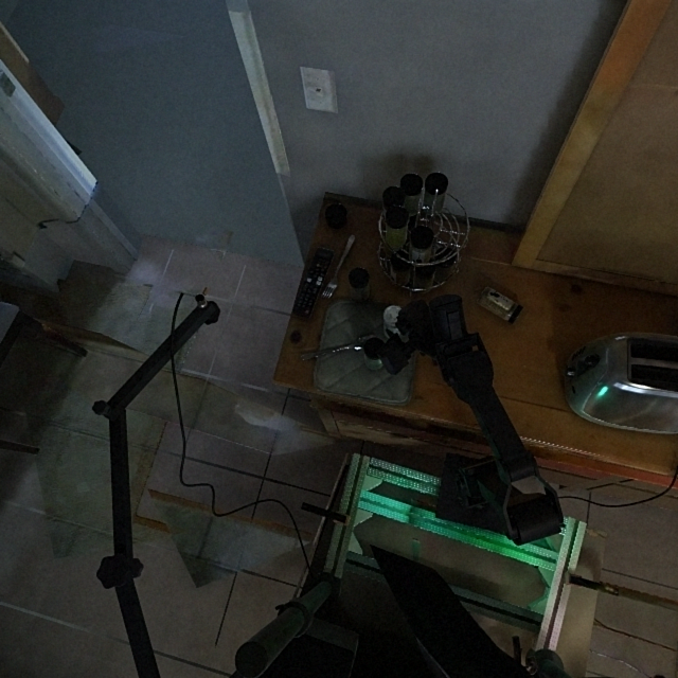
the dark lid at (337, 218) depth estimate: 1.32 m
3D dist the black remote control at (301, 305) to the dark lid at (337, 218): 0.23 m
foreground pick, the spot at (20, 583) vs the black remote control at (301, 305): the black remote control at (301, 305)
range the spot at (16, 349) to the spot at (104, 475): 0.65 m
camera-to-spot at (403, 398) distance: 1.19 m
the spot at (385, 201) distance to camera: 1.09 m
